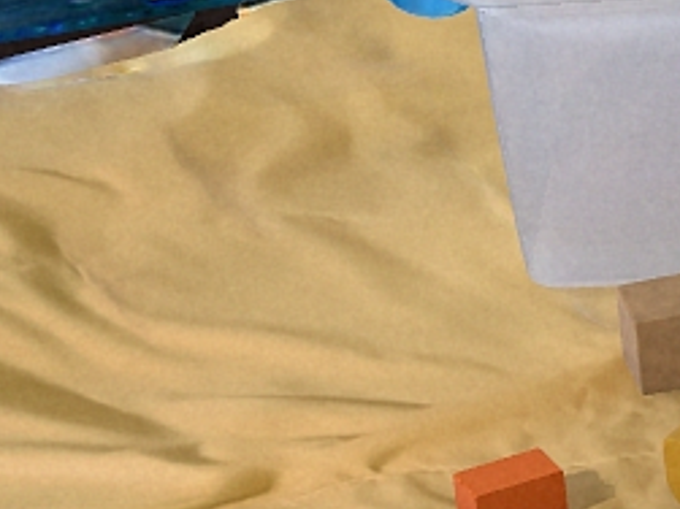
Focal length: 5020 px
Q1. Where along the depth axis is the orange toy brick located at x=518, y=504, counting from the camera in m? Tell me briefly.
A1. I'd say 1.69 meters.

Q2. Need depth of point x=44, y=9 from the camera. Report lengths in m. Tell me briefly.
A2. About 2.12 meters.

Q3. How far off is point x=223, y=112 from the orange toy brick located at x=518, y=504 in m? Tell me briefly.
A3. Straight line: 0.33 meters.

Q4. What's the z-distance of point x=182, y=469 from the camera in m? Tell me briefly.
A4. 1.76 meters or so.

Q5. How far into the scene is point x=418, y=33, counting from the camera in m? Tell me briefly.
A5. The camera is 2.03 meters from point x=418, y=33.

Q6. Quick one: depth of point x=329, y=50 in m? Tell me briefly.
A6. I'd estimate 2.03 meters.

